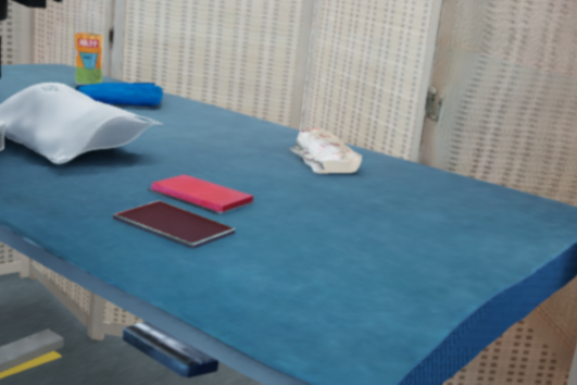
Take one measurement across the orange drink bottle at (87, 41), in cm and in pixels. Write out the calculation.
True size ≈ 5.9 cm
Edges: (74, 41), (102, 41)
Size in the image = 102 − 74 = 28 px
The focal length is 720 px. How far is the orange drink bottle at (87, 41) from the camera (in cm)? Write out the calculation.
Distance = focal length × true size ÷ size in the image = 720 × 5.9 ÷ 28 = 151.7 cm
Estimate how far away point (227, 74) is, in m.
1.709
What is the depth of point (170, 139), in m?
1.220
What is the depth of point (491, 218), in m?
1.004
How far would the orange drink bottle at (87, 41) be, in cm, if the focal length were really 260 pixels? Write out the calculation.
Distance = focal length × true size ÷ size in the image = 260 × 5.9 ÷ 28 = 54.8 cm
